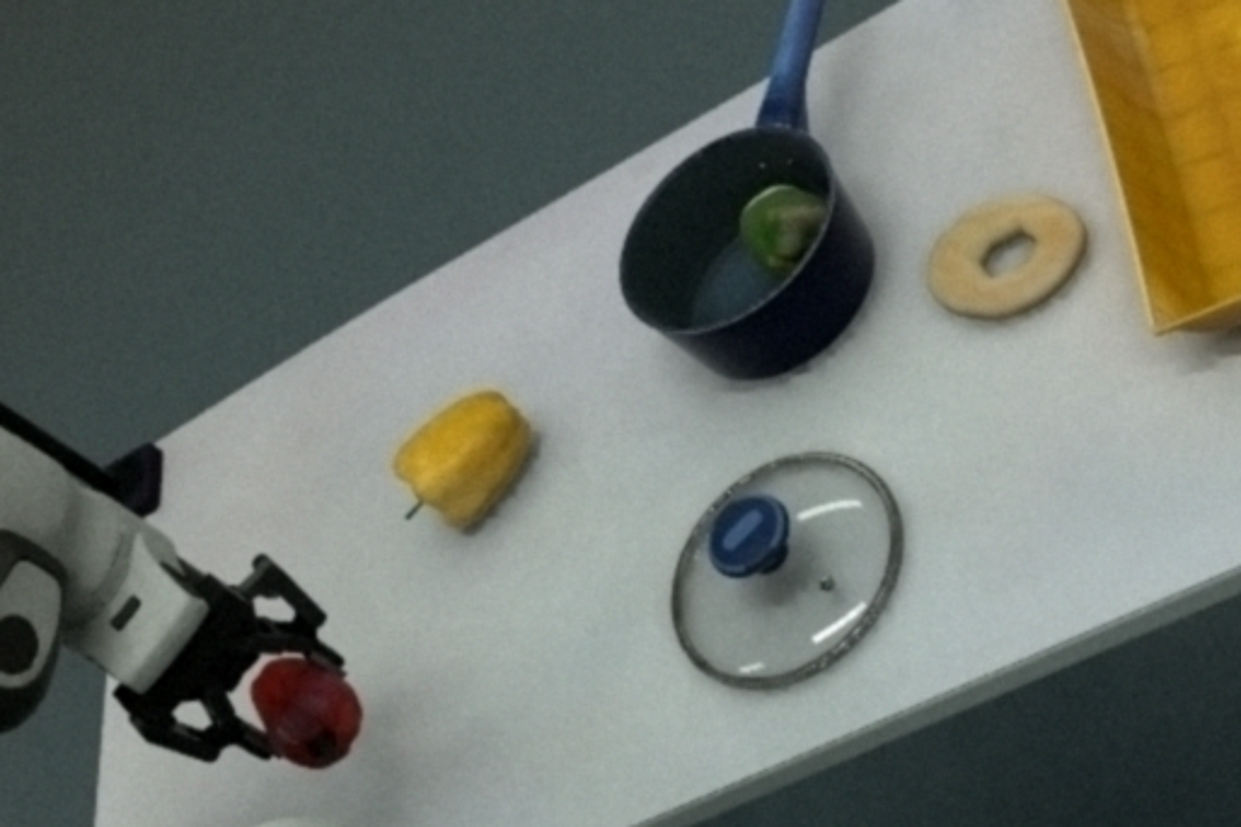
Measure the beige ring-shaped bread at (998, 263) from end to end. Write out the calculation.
True size ≈ 10.3 cm
Opposite edges: (948, 309), (1066, 203)
Size in the image = √((1066 - 948)² + (309 - 203)²) = 159 px
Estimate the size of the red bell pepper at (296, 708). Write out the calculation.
True size ≈ 8.1 cm
Opposite edges: (251, 685), (353, 739)
Size in the image = √((353 - 251)² + (739 - 685)²) = 115 px
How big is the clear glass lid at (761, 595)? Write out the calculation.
True size ≈ 17.1 cm
Opposite edges: (693, 664), (880, 478)
Size in the image = √((880 - 693)² + (664 - 478)²) = 264 px
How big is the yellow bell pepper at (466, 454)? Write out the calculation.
True size ≈ 11.6 cm
Opposite edges: (404, 517), (515, 406)
Size in the image = √((515 - 404)² + (517 - 406)²) = 157 px
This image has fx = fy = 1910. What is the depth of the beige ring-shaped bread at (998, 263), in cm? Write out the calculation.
Depth = focal length × true size / size in the image = 1910 × 10.3 / 159 = 123.7 cm
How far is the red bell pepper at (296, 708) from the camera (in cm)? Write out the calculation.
Depth = focal length × true size / size in the image = 1910 × 8.1 / 115 = 134.5 cm
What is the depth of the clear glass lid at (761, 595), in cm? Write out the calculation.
Depth = focal length × true size / size in the image = 1910 × 17.1 / 264 = 123.7 cm
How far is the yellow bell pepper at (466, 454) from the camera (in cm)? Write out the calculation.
Depth = focal length × true size / size in the image = 1910 × 11.6 / 157 = 141.1 cm
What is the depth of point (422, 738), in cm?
135.6
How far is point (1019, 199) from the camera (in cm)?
127.4
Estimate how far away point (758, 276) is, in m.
1.390
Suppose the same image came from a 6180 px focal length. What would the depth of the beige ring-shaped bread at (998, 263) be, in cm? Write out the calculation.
Depth = focal length × true size / size in the image = 6180 × 10.3 / 159 = 400.3 cm
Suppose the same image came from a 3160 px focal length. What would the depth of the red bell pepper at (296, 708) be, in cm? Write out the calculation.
Depth = focal length × true size / size in the image = 3160 × 8.1 / 115 = 222.6 cm
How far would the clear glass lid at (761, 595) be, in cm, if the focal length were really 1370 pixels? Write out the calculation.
Depth = focal length × true size / size in the image = 1370 × 17.1 / 264 = 88.7 cm
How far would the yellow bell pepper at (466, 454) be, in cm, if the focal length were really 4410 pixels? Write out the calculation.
Depth = focal length × true size / size in the image = 4410 × 11.6 / 157 = 325.8 cm
